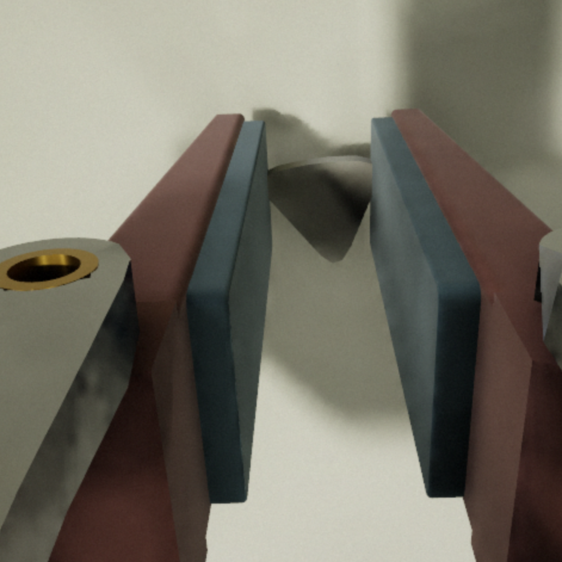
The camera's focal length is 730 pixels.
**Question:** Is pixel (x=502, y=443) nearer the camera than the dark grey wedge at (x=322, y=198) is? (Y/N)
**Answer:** Y

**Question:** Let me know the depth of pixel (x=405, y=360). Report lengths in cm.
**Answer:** It's roughly 7.2 centimeters from the lens.

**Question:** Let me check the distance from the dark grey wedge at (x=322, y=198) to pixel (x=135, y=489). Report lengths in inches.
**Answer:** They're about 2.8 inches apart.

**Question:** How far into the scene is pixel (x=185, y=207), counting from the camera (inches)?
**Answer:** 2.7 inches, roughly.

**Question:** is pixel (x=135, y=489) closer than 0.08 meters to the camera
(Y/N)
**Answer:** Y

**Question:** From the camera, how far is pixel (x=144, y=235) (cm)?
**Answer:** 6.1 centimeters from the camera.

